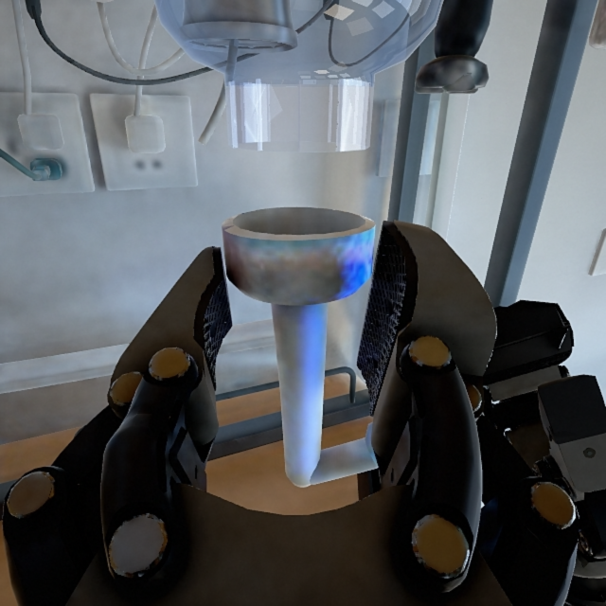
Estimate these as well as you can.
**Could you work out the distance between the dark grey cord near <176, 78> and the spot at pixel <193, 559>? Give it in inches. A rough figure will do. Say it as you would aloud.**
fourteen inches

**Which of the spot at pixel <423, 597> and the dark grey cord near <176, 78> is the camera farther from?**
the dark grey cord near <176, 78>

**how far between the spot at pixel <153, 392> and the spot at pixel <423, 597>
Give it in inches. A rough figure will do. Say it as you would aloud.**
two inches

